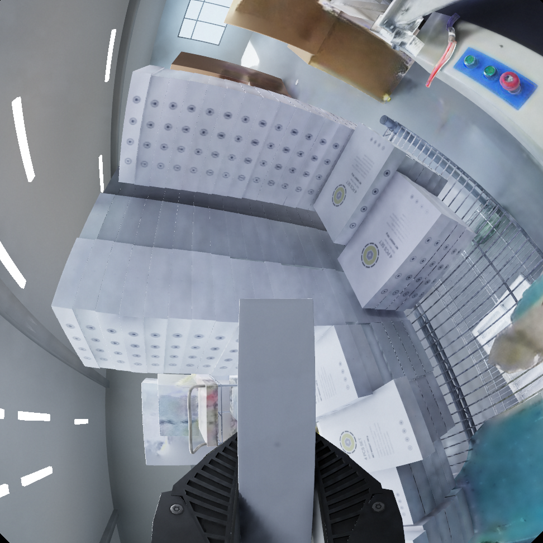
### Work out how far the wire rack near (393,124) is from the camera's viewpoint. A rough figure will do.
51 cm

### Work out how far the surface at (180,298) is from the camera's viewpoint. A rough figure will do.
30 cm

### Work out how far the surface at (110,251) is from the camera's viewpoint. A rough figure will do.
30 cm

